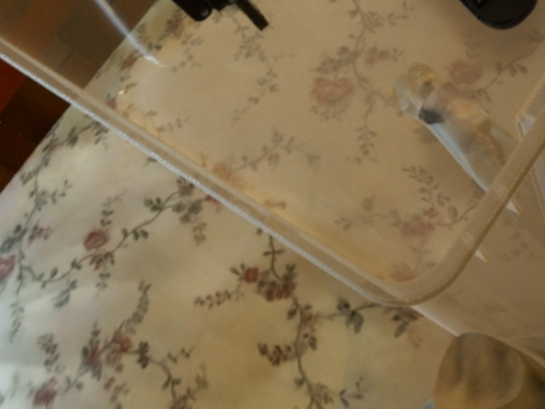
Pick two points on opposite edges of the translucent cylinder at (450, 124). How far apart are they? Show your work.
Physical span ≈ 3.8 cm
Endpoints: (438, 138), (473, 100)
Apparent span = √((473 − 438)² + (138 − 100)²) = 52 px
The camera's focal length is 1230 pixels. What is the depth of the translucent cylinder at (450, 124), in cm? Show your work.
Distance from the camera = focal length × physical span / apparent span = 1230 × 3.8 / 52 = 89.9 cm
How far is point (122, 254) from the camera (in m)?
1.033
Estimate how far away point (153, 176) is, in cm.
105.5
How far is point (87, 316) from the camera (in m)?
1.024
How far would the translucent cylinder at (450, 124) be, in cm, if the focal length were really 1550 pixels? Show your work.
Distance from the camera = focal length × physical span / apparent span = 1550 × 3.8 / 52 = 113.3 cm
